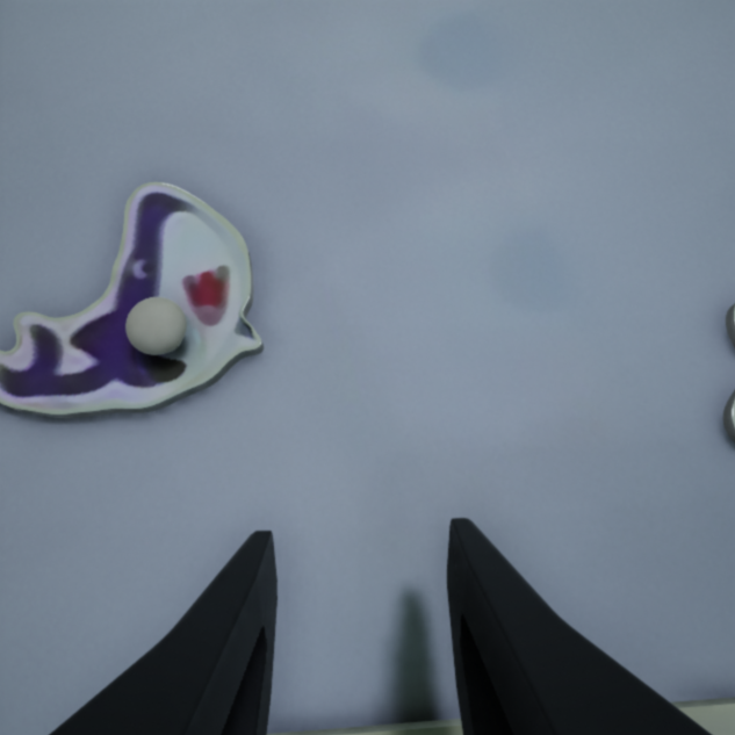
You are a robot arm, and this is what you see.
the point at (x=525, y=650) or the point at (x=712, y=293) farther away - the point at (x=712, y=293)
depth to the point at (x=47, y=297) - 16.2 centimeters
which farther the point at (x=276, y=393) vs the point at (x=617, y=28) - the point at (x=617, y=28)
sensor-to-point at (x=674, y=384) distance - 15.4 centimeters
camera range to the point at (x=595, y=135) - 17.3 centimeters
3D distance between the point at (x=276, y=393) and the point at (x=525, y=650) - 9.4 centimeters
